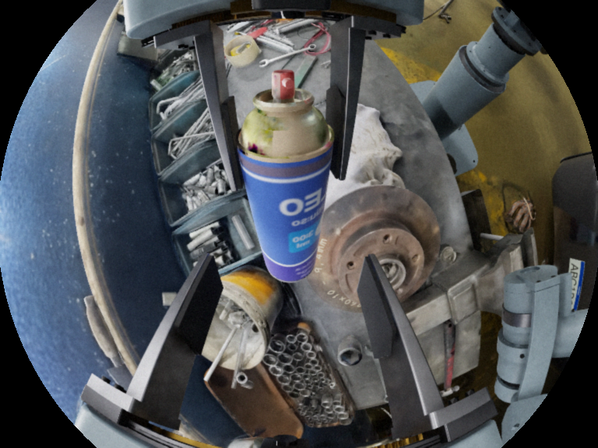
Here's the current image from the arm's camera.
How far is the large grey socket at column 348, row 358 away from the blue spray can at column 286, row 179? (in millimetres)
About 446mm.
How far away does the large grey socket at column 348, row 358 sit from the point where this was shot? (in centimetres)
About 38.9cm.
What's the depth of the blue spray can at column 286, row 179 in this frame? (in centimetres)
About 10.3cm.
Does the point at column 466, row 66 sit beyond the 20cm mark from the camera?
Yep.
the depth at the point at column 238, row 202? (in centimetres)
About 41.9cm.
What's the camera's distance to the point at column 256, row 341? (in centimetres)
About 37.9cm.
